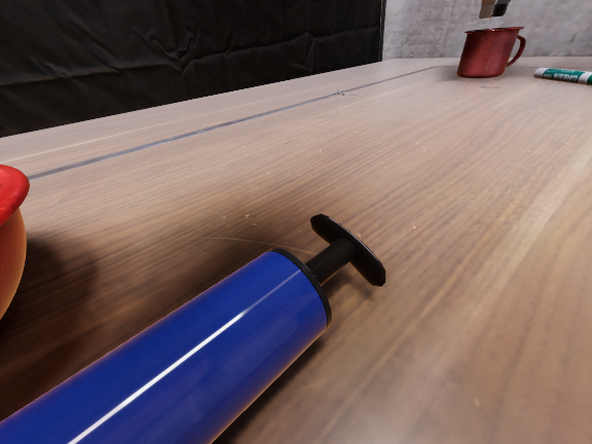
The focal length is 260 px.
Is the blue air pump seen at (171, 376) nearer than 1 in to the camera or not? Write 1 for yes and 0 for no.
0
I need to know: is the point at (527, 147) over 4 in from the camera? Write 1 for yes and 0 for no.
1
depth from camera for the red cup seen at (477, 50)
20.5 in
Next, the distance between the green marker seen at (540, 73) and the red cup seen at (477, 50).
4.4 in
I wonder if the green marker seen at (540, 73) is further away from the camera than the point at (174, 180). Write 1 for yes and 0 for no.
1
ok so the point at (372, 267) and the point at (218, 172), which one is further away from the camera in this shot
the point at (218, 172)
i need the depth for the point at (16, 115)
15.6 in
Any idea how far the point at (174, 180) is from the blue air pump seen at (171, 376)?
7.9 in
